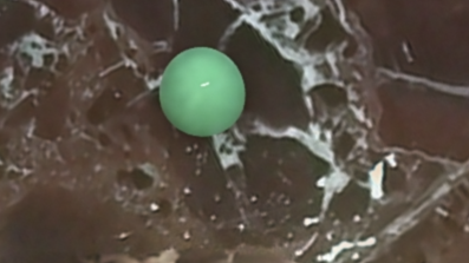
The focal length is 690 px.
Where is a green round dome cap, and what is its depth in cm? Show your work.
Location: (215, 89)
Edges: (159, 91), (244, 91)
Size in pixels = 244 - 159 = 85 px
True size: about 5.7 cm
Depth = focal length * true size / size in pixels = 690 * 5.7 / 85 = 46.3 cm
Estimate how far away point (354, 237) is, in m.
0.505
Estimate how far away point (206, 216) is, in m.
0.488
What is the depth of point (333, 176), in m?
0.510
